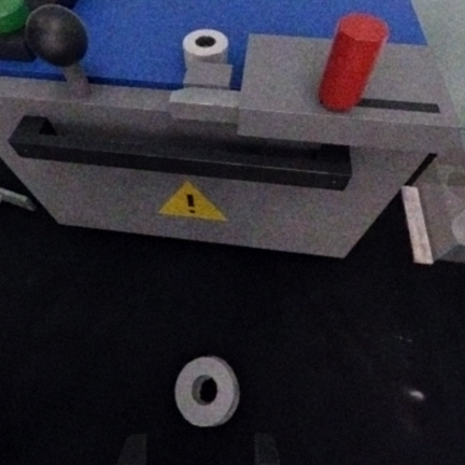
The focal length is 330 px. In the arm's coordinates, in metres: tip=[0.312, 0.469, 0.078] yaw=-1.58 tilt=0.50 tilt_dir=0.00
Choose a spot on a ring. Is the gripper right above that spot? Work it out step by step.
Ring: pixel (200, 413)
Spot straight below the gripper: (206, 446)
Offset right in the image ≈ -0.003 m
Offset up in the image ≈ 0.017 m
Image right, in the arm's axes = (cos(yaw), sin(yaw)) = (cos(-1.58), sin(-1.58)) = (-0.009, -1.000)
Image up, in the arm's axes = (-sin(yaw), cos(yaw)) = (1.000, -0.009)
Move = offset right · image right + offset up · image up = -0.003 · (-0.009, -1.000) + 0.017 · (1.000, -0.009) = (0.017, 0.003) m
Goal = tip + move = (0.312, 0.469) + (0.017, 0.003) = (0.329, 0.472) m
Length of the move = √(0.017² + 0.003²) = 0.017 m
Lined up (within 0.02 m)? 0.017 < 0.02, so yes
